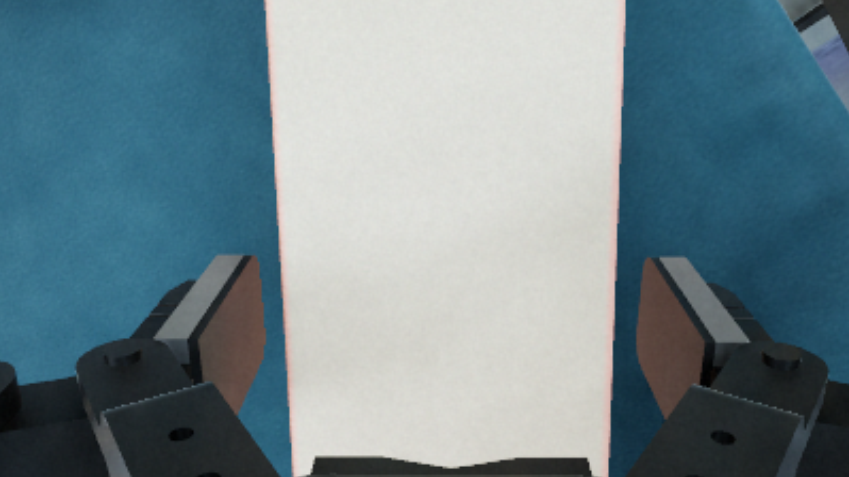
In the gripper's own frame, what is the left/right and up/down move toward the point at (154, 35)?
left by 0.077 meters, up by 0.042 meters
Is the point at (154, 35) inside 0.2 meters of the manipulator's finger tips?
yes
